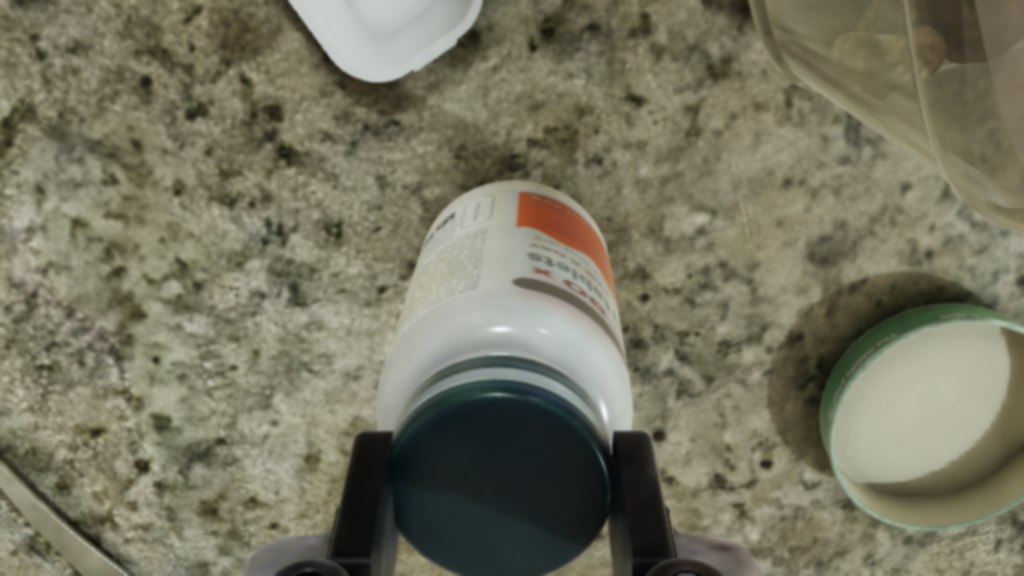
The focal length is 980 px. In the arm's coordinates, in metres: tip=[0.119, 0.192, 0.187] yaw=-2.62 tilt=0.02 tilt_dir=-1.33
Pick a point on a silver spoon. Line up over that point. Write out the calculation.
Silver spoon: at (84, 550)
Spot straight below the gripper: (502, 279)
Gap right in the image ≈ -0.137 m
Gap up in the image ≈ -0.101 m
Image right, in the arm's axes = (cos(yaw), sin(yaw)) = (cos(-2.62), sin(-2.62)) = (-0.867, -0.498)
Image up, in the arm's axes = (-sin(yaw), cos(yaw)) = (0.498, -0.867)
Move = gap right × image right + gap up × image up = -0.137 × (-0.867, -0.498) + (-0.101) × (0.498, -0.867) = (0.068, 0.156) m
Goal = tip + move = (0.119, 0.192) + (0.068, 0.156) = (0.187, 0.348) m
Distance to move = √(0.068² + 0.156²) = 0.170 m
Lined up before the move (within 0.02 m)? 0.170 ≥ 0.02, so no
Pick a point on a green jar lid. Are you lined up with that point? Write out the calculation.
Green jar lid: at (910, 450)
Spot straight below the gripper: (502, 279)
Gap right in the image ≈ 0.129 m
Gap up in the image ≈ -0.068 m
Image right, in the arm's axes = (cos(yaw), sin(yaw)) = (cos(-2.62), sin(-2.62)) = (-0.867, -0.498)
Image up, in the arm's axes = (-sin(yaw), cos(yaw)) = (0.498, -0.867)
Move = gap right × image right + gap up × image up = 0.129 × (-0.867, -0.498) + (-0.068) × (0.498, -0.867) = (-0.146, -0.005) m
Goal = tip + move = (0.119, 0.192) + (-0.146, -0.005) = (-0.027, 0.187) m
Distance to move = √((-0.146)² + (-0.005)²) = 0.146 m
Lined up (within 0.02 m)? 0.146 ≥ 0.02, so no
